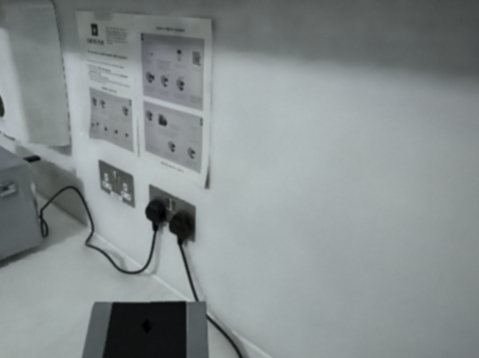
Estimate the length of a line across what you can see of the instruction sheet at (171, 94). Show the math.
Real size ≈ 29.5 cm
Edge pixels: (171, 17), (171, 172)
Size in pixels = 172 - 17 = 155 px
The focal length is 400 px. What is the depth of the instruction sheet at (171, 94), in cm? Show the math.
Depth = focal length * real size / size in pixels = 400 * 29.5 / 155 = 76.1 cm
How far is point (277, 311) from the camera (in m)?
0.719
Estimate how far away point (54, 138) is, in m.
1.081
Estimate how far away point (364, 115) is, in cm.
50.9
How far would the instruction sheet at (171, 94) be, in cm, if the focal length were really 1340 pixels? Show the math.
Depth = focal length * real size / size in pixels = 1340 * 29.5 / 155 = 255.0 cm
